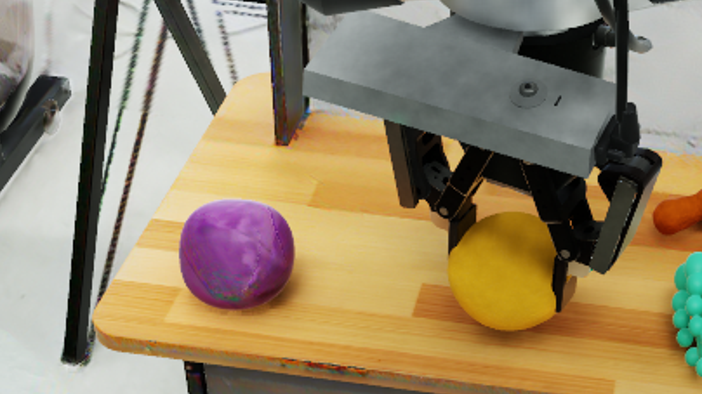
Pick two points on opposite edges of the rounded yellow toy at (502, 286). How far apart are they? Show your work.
True size ≈ 6.4 cm
Opposite edges: (502, 211), (502, 329)
Size in pixels = 329 - 211 = 118 px
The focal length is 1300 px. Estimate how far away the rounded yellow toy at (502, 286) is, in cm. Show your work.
Depth = focal length * true size / size in pixels = 1300 * 6.4 / 118 = 70.5 cm
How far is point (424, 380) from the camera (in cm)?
69.1
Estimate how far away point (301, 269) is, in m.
0.757
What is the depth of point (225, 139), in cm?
86.3
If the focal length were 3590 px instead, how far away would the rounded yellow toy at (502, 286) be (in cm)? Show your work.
Depth = focal length * true size / size in pixels = 3590 * 6.4 / 118 = 194.7 cm
